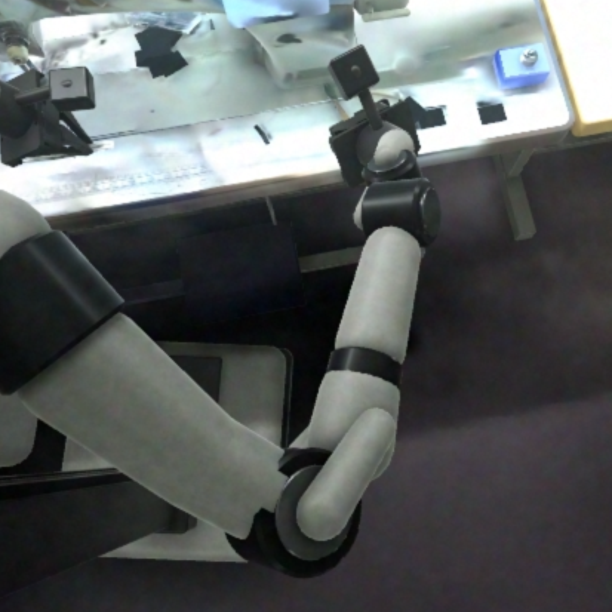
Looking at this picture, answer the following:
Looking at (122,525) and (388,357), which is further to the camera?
(122,525)

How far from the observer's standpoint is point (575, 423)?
4.646 ft

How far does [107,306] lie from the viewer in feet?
1.178

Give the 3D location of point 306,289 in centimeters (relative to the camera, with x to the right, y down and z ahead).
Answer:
(0.4, -4.2, 155.9)

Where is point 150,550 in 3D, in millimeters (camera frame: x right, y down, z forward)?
(-324, 518, 1255)

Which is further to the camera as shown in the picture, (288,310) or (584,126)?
(288,310)

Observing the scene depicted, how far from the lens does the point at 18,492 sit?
2.177 ft

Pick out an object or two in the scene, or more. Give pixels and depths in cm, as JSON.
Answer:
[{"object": "small blue block", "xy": [540, 73], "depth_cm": 79.4}]

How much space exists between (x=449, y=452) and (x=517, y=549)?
28.0 centimetres

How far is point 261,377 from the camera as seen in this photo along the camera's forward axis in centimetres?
131.9

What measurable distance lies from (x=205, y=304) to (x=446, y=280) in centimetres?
63.9

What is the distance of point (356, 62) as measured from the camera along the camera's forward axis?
2.013 feet

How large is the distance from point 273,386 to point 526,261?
0.768 metres

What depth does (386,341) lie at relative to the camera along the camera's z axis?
1.543 ft

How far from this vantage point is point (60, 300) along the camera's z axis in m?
0.340

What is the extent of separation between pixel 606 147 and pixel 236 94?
1.220 m

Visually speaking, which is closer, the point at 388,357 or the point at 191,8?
the point at 388,357

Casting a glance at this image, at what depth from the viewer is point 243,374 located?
1324 millimetres
